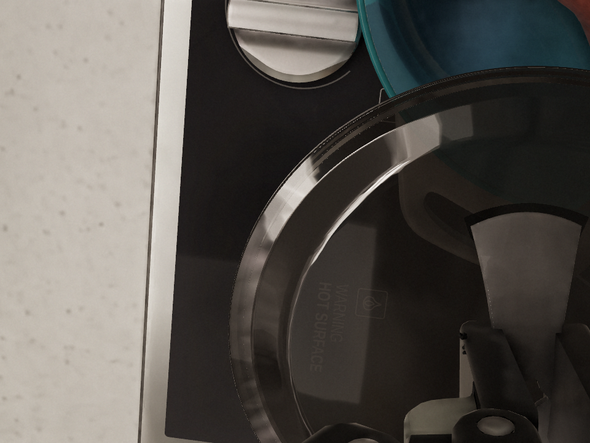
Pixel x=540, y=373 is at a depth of 159mm.
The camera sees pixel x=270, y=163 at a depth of 298mm.
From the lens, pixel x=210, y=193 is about 303mm away.
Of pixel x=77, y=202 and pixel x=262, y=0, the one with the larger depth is pixel x=77, y=202.
